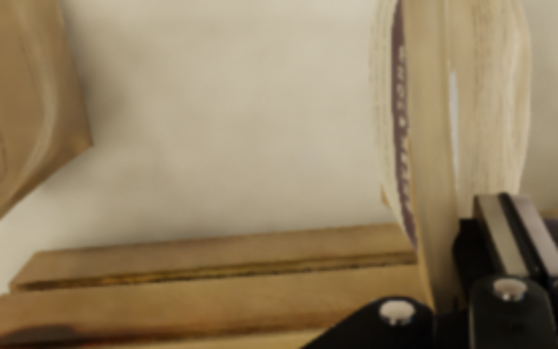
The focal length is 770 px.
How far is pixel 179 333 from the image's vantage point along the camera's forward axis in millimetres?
328

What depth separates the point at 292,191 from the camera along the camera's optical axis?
39.8 cm

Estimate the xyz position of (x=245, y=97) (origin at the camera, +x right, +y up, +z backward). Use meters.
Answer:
(-0.016, 0.039, -0.382)

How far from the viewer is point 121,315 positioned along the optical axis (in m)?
0.345

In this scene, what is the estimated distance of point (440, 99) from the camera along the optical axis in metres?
0.138

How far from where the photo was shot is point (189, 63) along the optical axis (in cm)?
37.8

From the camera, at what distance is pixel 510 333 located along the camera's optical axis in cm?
10.9

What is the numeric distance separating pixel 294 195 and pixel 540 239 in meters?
0.263

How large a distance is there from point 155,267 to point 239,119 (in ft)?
0.269

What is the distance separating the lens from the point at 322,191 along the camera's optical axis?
0.397m

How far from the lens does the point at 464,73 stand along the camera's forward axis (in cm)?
15.7

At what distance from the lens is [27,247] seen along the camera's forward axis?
417mm

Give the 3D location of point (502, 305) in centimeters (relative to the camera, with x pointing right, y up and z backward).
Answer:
(3.4, -2.0, -11.6)

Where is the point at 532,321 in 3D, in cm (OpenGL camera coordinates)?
(3.7, -2.1, -11.1)
